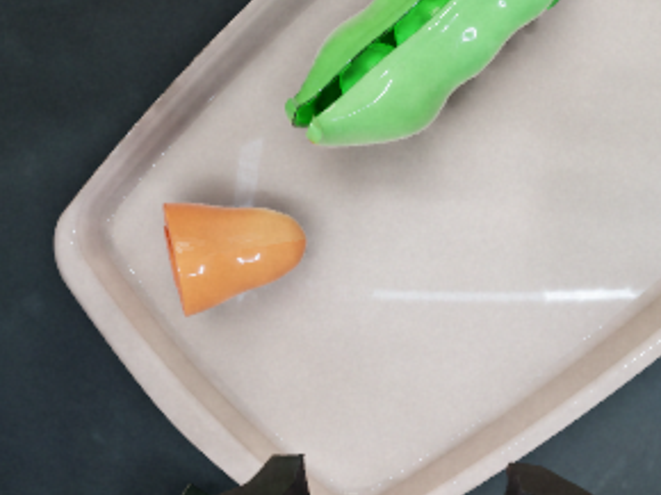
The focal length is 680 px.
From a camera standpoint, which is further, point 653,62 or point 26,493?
point 26,493

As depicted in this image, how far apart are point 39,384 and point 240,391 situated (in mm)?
85

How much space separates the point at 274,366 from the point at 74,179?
0.09 m

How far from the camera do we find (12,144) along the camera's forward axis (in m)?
0.22

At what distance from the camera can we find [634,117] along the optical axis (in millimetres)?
173

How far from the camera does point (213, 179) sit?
0.668ft

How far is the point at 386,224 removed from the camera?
0.20m

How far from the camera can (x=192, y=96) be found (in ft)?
0.64

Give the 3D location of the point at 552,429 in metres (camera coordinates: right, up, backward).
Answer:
(0.065, -0.055, -0.191)

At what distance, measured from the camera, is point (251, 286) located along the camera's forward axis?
0.19m

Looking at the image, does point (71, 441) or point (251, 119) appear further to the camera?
point (71, 441)

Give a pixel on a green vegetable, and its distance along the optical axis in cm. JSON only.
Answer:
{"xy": [427, 51], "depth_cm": 15.6}

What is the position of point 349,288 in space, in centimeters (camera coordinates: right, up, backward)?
(0.6, -1.2, -20.3)

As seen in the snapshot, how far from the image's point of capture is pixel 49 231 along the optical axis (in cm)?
22.5

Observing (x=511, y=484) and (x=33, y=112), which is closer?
(x=511, y=484)

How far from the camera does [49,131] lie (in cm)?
21.5

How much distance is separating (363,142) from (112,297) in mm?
99

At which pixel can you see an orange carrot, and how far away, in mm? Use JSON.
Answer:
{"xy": [197, 238], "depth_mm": 181}
